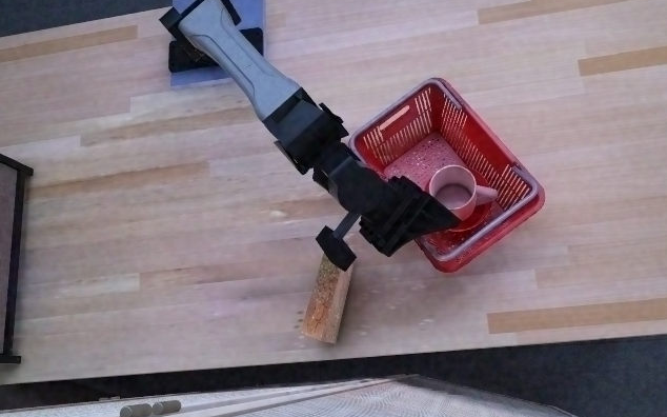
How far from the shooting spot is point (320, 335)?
37.75 inches

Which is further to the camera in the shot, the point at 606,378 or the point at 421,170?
the point at 606,378

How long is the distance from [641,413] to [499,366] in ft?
1.27

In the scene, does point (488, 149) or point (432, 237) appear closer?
point (488, 149)

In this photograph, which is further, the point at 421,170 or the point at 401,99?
the point at 421,170

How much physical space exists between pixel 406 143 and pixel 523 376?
3.094ft

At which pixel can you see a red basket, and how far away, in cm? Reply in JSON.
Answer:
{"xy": [484, 138], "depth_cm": 98.1}

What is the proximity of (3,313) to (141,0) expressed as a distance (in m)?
1.51

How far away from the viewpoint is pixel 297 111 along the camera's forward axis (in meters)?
0.75

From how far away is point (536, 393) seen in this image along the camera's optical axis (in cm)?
169.8

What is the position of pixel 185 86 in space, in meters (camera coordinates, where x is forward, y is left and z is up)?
(1.254, 0.302, 0.249)

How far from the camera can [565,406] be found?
167.4cm

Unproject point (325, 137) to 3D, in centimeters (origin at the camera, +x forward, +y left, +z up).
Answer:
(76.0, 0.9, 8.8)

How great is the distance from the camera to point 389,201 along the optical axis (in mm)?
803

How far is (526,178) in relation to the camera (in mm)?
908

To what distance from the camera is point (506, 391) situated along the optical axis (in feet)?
5.63

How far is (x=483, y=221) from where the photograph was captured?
1068 mm

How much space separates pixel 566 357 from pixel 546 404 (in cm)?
14.4
